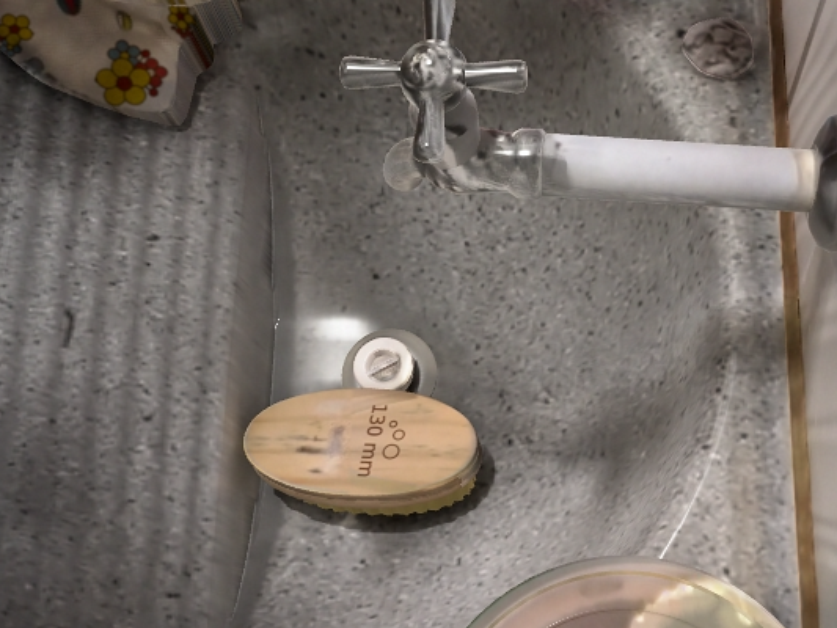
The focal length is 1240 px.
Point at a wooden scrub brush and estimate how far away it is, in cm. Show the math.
Pixel: (418, 448)
Edge pixels: (245, 451), (481, 451)
Size in the image = 481 - 245 = 236 px
Physical size ≈ 13.5 cm
Depth = focal length × physical size / size in the image = 1240 × 13.5 / 236 = 70.9 cm
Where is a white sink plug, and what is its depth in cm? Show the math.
Pixel: (382, 355)
Edge pixels: (353, 364), (412, 364)
Size in the image = 412 - 353 = 59 px
Physical size ≈ 3.5 cm
Depth = focal length × physical size / size in the image = 1240 × 3.5 / 59 = 73.6 cm
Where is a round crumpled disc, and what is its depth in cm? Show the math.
Pixel: (731, 52)
Edge pixels: (695, 23), (744, 72)
Size in the image = √((744 - 695)² + (72 - 23)²) = 69 px
Physical size ≈ 3.4 cm
Depth = focal length × physical size / size in the image = 1240 × 3.4 / 69 = 61.1 cm
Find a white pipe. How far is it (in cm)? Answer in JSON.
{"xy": [573, 165], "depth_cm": 45.6}
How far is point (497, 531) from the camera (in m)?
0.695
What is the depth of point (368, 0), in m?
0.699
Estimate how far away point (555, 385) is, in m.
0.720
